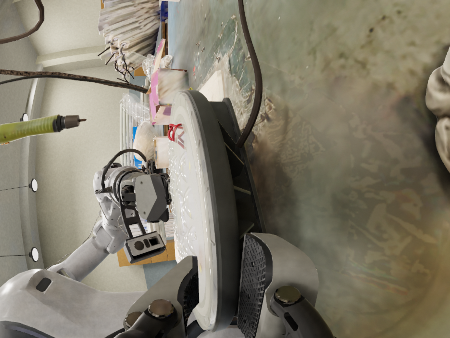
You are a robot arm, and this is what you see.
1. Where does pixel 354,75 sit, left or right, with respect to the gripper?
Relative to my fingers, pixel 354,75 is on my right.
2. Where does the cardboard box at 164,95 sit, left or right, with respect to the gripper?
Relative to my fingers, the cardboard box at 164,95 is on my left.
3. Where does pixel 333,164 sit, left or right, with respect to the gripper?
Relative to my fingers, pixel 333,164 is on my right.
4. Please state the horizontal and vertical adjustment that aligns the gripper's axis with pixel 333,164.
The in-plane displacement from the gripper axis to pixel 333,164 amounts to 0.074 metres to the right and 0.050 metres up.
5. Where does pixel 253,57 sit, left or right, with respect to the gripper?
Relative to my fingers, pixel 253,57 is on my right.
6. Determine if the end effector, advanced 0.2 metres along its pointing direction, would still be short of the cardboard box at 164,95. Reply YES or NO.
YES.
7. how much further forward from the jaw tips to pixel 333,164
Only counting the approach direction, pixel 333,164 is forward of the fingertip plane by 0.026 metres.
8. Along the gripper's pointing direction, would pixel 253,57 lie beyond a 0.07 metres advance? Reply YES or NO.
NO.
